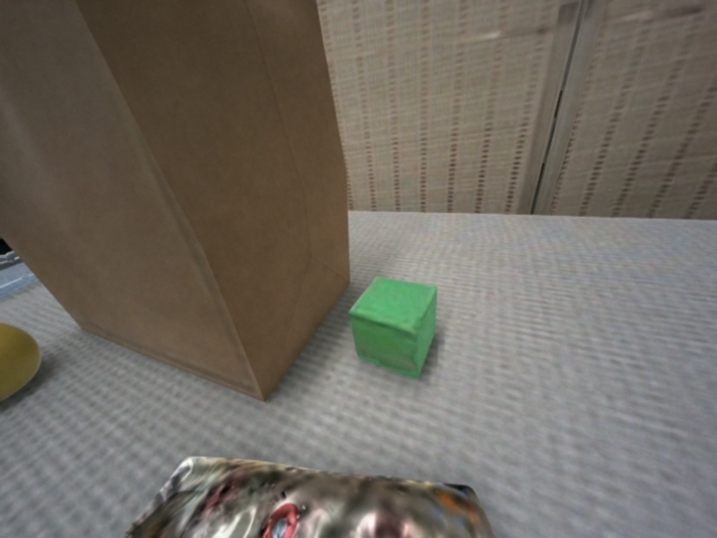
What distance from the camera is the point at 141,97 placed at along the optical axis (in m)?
0.10

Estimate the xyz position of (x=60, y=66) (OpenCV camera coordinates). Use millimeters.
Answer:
(-126, -85, 106)

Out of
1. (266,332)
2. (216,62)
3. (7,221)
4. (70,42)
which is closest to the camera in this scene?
(70,42)

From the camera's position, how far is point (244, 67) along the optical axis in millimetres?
136

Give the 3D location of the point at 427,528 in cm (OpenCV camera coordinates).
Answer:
(2.6, 9.9, 9.5)

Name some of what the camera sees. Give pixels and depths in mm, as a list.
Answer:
- green block (402, 347): 176 mm

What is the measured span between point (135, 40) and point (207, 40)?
0.107 feet

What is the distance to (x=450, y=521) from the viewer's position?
100 mm

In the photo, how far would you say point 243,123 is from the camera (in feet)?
0.45

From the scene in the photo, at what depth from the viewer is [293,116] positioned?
0.17 m

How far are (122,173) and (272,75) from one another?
10.1 cm

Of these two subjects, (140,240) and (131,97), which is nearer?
(131,97)

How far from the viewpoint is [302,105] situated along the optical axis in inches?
7.13

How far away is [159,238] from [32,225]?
170 millimetres

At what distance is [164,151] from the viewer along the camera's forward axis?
0.10 meters

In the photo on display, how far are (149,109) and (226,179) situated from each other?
0.120 feet

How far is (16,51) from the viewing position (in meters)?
0.12

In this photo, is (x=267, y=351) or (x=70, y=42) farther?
(x=267, y=351)
